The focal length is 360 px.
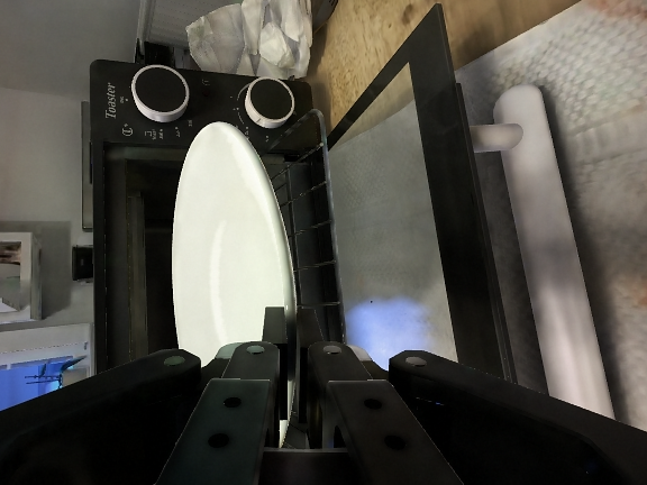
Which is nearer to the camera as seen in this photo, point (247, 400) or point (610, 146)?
point (247, 400)

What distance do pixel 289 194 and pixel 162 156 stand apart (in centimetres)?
11.3

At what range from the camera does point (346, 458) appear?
0.06 metres

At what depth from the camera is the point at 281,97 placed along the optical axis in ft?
1.00

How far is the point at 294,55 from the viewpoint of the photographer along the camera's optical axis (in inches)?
14.33

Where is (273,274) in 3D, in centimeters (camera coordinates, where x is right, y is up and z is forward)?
(-2.3, -1.4, 15.9)

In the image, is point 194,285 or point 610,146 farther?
point 194,285

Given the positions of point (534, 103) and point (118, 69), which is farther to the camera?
point (118, 69)

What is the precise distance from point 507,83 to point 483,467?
0.640 feet

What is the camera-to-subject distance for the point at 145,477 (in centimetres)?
6.9

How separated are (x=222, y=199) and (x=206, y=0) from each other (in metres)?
1.73

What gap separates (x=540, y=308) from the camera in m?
0.17

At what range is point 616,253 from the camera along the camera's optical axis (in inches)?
6.72

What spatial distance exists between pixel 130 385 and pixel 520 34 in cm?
24.1

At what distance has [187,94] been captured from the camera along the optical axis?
0.27 m

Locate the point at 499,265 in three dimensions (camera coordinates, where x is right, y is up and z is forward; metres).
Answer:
(0.095, -0.013, 0.211)

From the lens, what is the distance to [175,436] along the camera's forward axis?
2.88 inches
